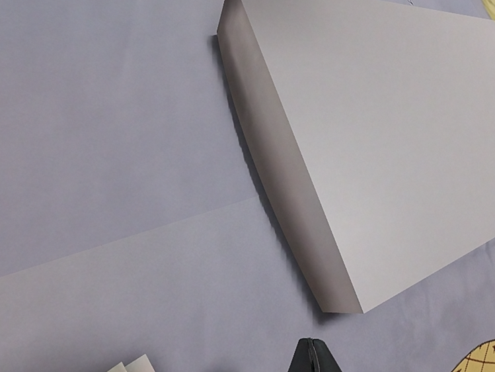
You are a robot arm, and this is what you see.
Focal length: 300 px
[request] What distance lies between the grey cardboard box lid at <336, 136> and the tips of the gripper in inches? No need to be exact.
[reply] ~4 in
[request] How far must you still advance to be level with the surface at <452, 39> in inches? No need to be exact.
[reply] ~9 in
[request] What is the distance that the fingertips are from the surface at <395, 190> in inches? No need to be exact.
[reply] ~4 in
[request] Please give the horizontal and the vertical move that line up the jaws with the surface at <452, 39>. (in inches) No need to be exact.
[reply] right: 5 in and up: 5 in
